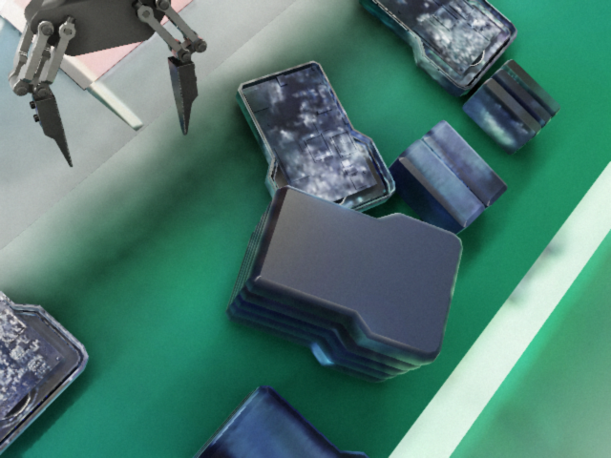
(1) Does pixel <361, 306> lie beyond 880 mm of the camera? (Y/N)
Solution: N
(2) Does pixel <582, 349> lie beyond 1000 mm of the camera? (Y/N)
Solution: N
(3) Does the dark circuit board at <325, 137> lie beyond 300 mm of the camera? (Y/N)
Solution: Y
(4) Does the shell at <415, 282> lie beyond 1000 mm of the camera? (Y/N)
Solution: N
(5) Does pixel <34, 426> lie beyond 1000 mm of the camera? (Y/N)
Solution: N
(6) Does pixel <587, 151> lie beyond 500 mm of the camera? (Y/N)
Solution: Y
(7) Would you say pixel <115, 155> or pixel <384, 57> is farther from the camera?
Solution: pixel <384, 57>
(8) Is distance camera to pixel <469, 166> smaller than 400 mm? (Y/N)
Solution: N
